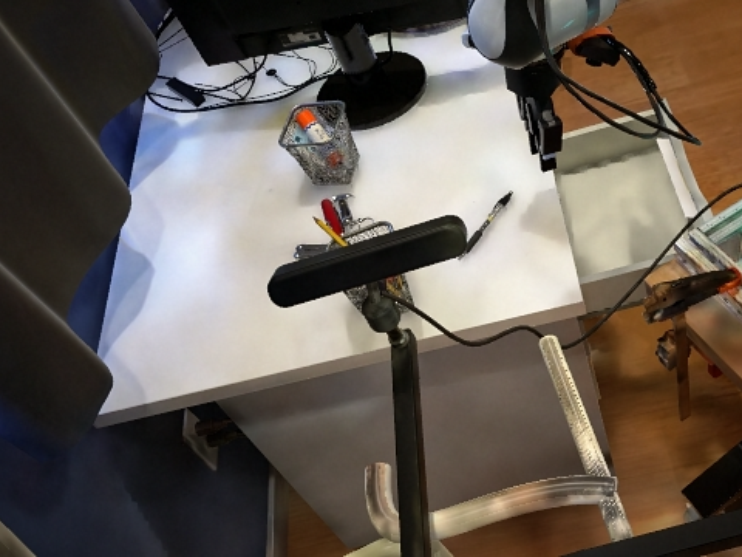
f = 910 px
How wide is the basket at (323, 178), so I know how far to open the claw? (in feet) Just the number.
0.3

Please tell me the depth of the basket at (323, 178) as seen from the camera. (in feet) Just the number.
4.9

